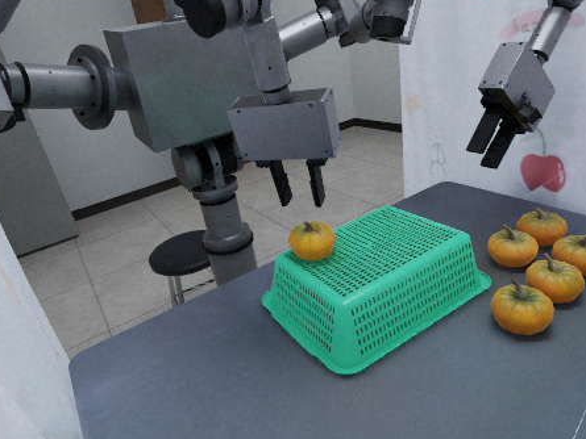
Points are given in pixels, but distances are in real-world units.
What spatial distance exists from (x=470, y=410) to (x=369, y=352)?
0.15m

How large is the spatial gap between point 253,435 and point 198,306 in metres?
0.32

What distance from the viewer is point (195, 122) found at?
2.977 feet

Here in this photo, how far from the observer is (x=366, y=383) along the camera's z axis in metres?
0.57

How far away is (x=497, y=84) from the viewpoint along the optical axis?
2.156ft

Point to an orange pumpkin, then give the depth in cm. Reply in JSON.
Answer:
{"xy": [555, 288], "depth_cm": 63.9}

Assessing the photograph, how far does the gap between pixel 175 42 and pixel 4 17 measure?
30.2 cm

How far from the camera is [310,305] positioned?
642 mm

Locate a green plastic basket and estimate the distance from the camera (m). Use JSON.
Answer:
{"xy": [447, 266], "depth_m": 0.669}

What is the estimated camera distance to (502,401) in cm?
51.9

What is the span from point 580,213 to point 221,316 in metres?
0.78

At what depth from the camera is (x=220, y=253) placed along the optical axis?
1.09m

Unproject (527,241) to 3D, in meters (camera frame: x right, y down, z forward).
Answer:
(0.413, 0.039, 0.736)

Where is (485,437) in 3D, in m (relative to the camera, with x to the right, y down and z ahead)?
(0.222, 0.253, 0.481)

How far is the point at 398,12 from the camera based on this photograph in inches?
27.62

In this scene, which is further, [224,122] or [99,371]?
[224,122]

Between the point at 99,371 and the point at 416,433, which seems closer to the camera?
the point at 416,433

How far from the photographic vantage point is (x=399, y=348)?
62.0cm

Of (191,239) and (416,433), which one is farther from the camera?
(191,239)
